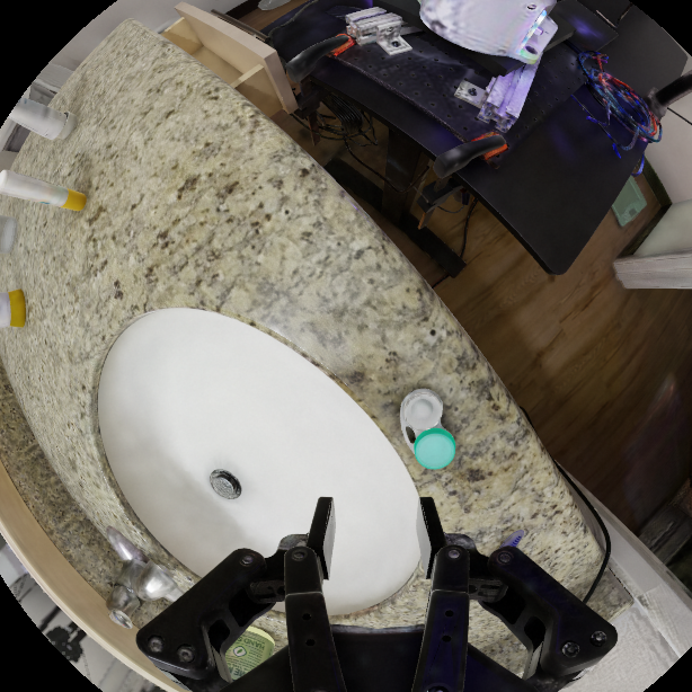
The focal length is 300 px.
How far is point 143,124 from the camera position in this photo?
204 mm

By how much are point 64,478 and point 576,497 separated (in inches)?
33.97

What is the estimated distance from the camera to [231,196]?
207 mm

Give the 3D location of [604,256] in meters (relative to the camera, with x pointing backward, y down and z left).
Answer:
(-0.920, -0.407, -1.120)

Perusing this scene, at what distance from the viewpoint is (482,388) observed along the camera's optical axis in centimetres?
20.8

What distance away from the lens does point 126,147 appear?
209mm

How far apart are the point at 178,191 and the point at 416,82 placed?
1.017ft

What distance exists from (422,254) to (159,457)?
0.98m

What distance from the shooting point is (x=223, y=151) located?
0.20 meters

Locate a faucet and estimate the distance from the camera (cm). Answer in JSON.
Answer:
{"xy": [144, 583], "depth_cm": 19.0}

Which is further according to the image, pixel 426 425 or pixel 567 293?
pixel 567 293

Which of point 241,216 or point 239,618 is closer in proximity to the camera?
point 239,618

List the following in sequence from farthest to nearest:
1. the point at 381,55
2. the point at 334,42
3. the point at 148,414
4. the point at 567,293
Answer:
the point at 567,293
the point at 148,414
the point at 381,55
the point at 334,42

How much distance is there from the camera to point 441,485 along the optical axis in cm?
22.2

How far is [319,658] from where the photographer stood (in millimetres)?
44

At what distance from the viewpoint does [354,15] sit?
21.8cm

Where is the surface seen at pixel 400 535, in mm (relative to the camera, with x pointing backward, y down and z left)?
(-307, 230, -62)

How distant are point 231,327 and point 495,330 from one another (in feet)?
3.23
